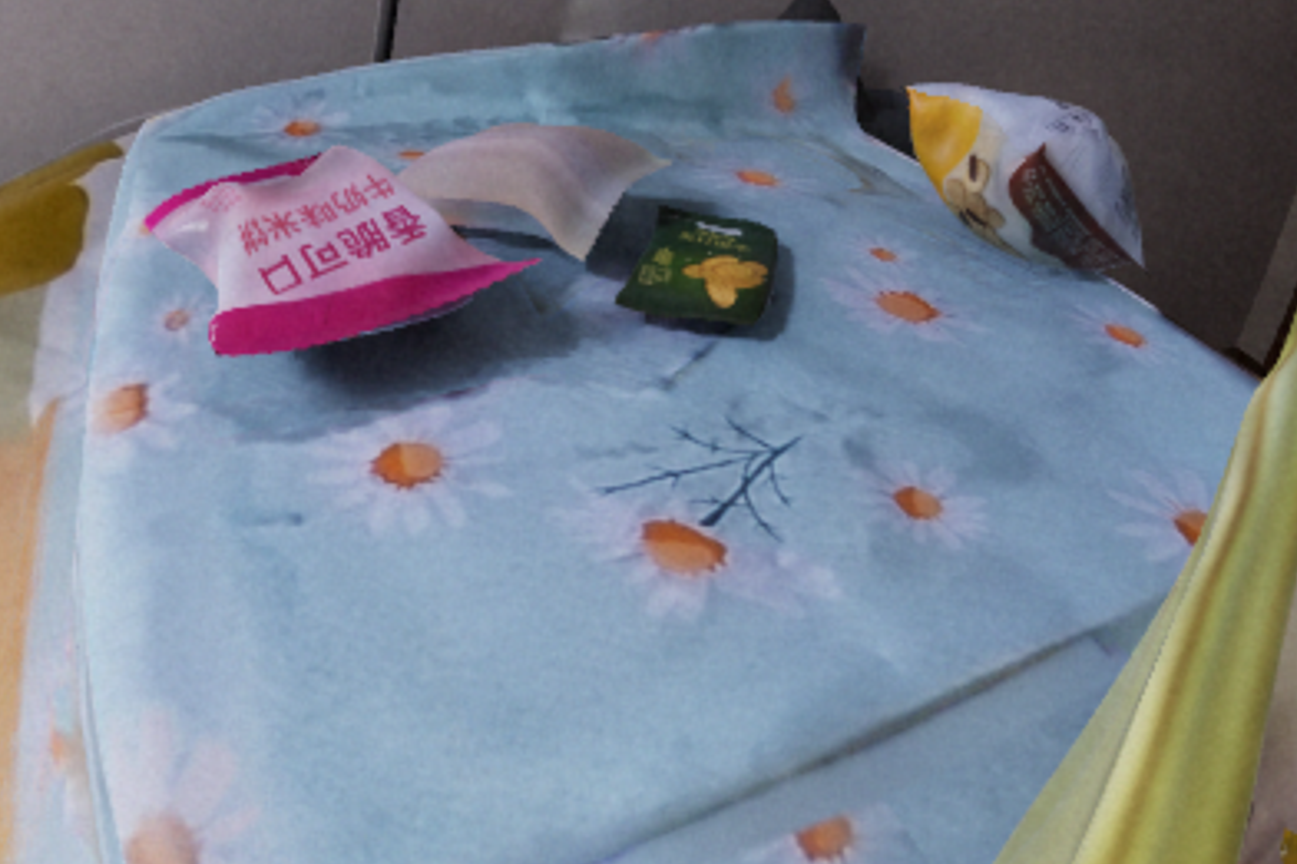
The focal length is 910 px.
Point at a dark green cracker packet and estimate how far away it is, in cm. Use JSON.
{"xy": [703, 253], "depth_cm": 34.9}
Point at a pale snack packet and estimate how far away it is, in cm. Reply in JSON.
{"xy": [507, 183], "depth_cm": 33.2}
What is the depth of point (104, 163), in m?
0.616
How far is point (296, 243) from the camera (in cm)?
25.3
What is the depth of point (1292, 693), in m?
0.137
